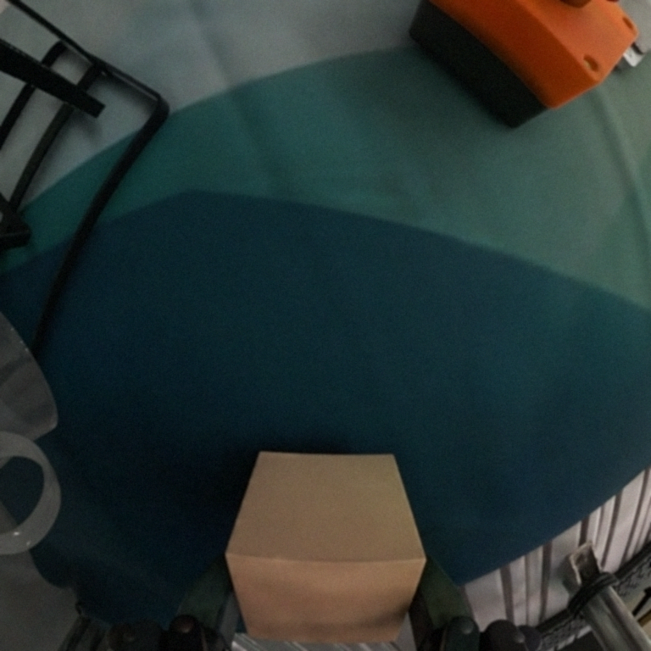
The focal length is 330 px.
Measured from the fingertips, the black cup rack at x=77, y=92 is 8 inches away.
